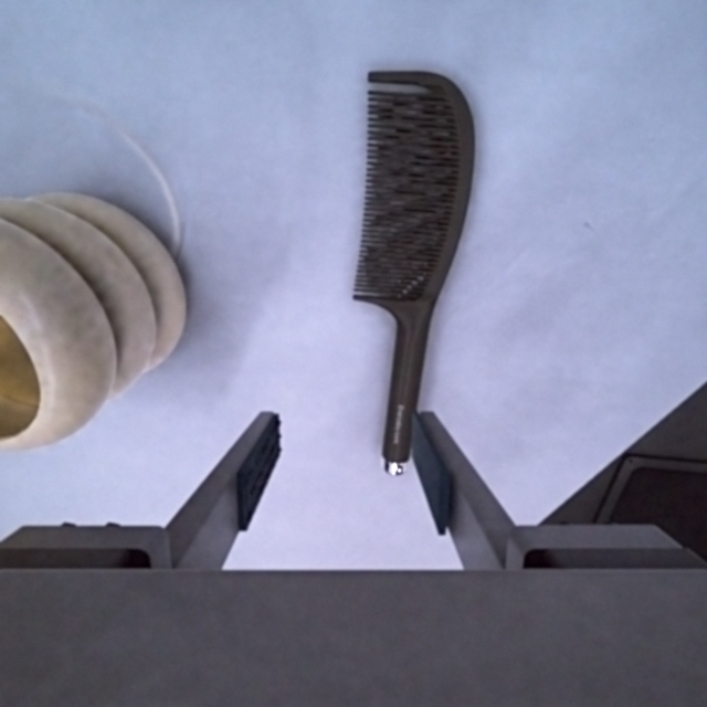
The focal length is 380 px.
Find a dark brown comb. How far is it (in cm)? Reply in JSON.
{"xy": [412, 349], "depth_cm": 20.9}
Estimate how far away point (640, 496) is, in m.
0.631
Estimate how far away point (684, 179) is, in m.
0.179
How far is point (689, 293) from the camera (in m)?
0.201
